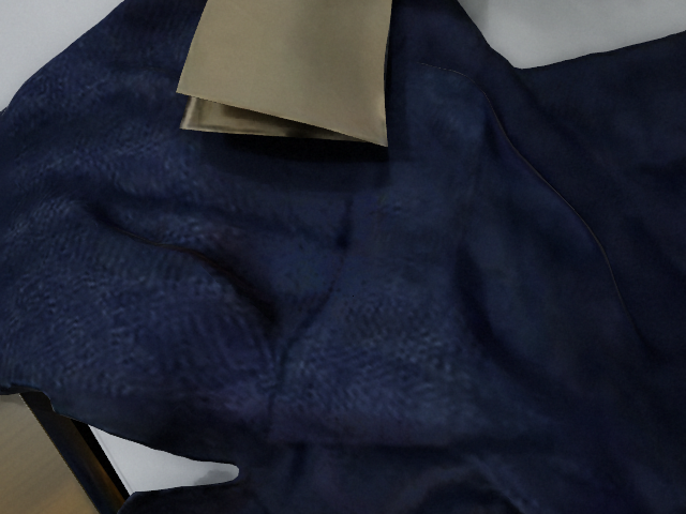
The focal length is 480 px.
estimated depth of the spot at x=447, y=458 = 26.4 cm
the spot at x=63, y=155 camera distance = 27.4 cm
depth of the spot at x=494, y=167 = 27.8 cm
